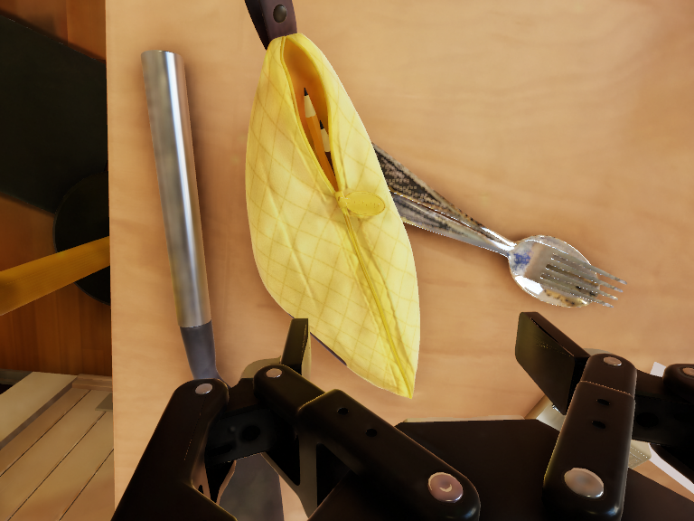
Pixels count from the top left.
### The silver fork at <524, 258> — depth?
The depth of the silver fork at <524, 258> is 10.2 in.

### How far into the scene is the yellow pouch at <347, 235>, counting from the camera?
The range from the camera to the yellow pouch at <347, 235> is 8.1 in.

### How far is the silver fork at <524, 258> from the black spatula at <167, 103>?
The distance of the silver fork at <524, 258> from the black spatula at <167, 103> is about 9.3 in.

### How far away does the black spatula at <167, 103> sit from the point where this was shot?
The distance from the camera to the black spatula at <167, 103> is 8.4 in.

### What's the camera depth reading for the spot at <514, 454>?
From the viewpoint of this photo, the spot at <514, 454> is 3.3 in away.

### How much distance lies between the spoon at <407, 186> and the spot at <421, 400>, point to point?
The spoon at <407, 186> and the spot at <421, 400> sit about 6.3 in from each other.

### Estimate the distance between the camera and the spot at <340, 245>.
The distance from the camera to the spot at <340, 245> is 8.1 in.

### Need to know if the spot at <250, 244> is further from the camera than the spot at <333, 305>. Reply YES or NO.
YES

